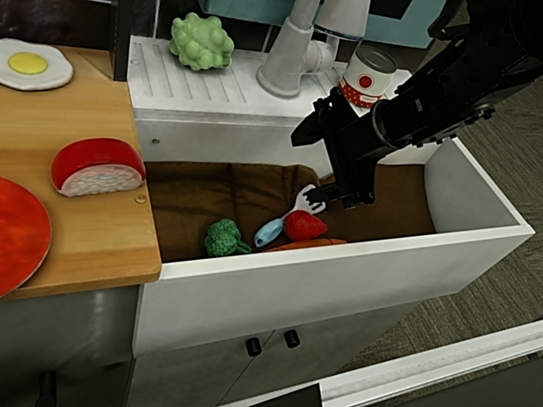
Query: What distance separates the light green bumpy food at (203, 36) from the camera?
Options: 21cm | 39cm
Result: 39cm
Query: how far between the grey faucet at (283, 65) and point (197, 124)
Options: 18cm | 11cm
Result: 11cm
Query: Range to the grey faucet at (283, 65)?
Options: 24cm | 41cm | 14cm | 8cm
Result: 41cm
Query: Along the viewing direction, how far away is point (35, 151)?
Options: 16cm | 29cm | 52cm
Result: 29cm
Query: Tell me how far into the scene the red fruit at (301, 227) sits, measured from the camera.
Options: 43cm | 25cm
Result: 43cm
